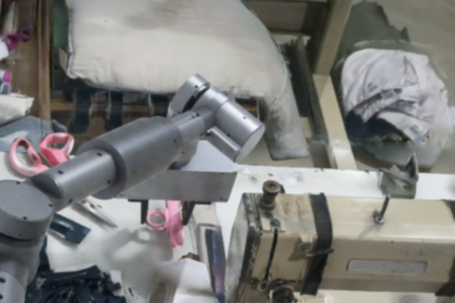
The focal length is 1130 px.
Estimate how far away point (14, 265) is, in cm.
94.2
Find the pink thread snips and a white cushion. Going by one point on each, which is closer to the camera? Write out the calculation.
Pink thread snips: at (169, 227), depth ≈ 152.2 cm
White cushion: at (135, 53), depth ≈ 209.3 cm
Depths: 152.2 < 209.3
Answer: pink thread snips
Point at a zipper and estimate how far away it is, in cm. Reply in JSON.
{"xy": [63, 229], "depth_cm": 152.2}
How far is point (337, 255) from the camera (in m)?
1.30
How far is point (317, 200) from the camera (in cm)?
132.3
